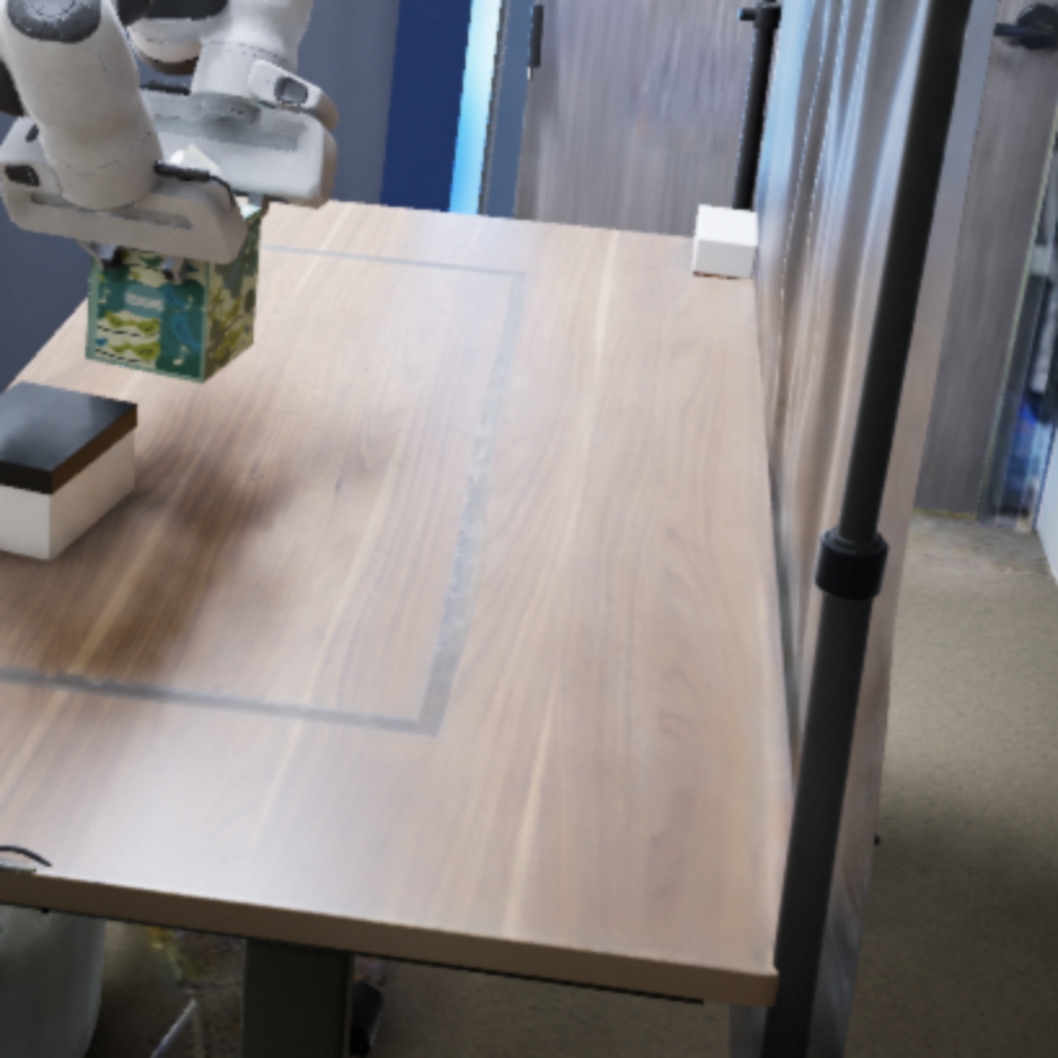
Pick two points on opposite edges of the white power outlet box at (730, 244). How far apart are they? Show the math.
True size ≈ 7.5 cm
Endpoints: (693, 240), (757, 247)
Size in the image = √((757 - 693)² + (247 - 240)²) = 64 px
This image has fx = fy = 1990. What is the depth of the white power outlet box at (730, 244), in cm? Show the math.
Distance from the camera = focal length · true size / size in the image = 1990 · 7.5 / 64 = 233.2 cm
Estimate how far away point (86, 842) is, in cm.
126.4
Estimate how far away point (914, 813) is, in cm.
291.2
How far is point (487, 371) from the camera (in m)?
2.060
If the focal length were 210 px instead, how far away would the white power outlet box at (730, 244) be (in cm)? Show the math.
Distance from the camera = focal length · true size / size in the image = 210 · 7.5 / 64 = 24.6 cm
